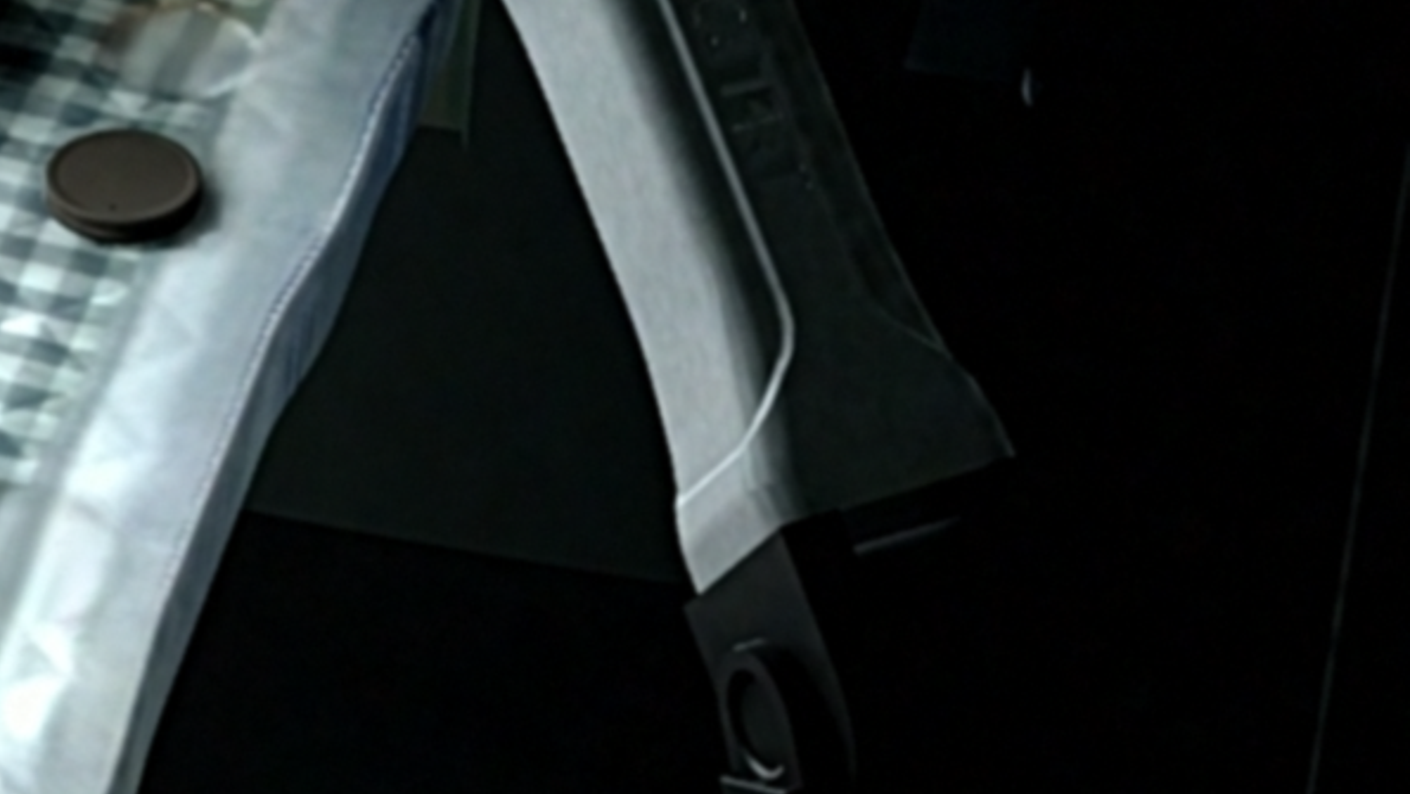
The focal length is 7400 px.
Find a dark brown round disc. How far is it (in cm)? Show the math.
Pixel: (152, 169)
Edge pixels: (45, 186), (200, 186)
Size in the image = 200 - 45 = 155 px
Physical size ≈ 4.2 cm
Distance = focal length · physical size / size in the image = 7400 · 4.2 / 155 = 200.5 cm
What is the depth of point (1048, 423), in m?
2.122
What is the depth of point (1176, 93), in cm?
201.3
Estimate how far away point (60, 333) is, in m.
1.955
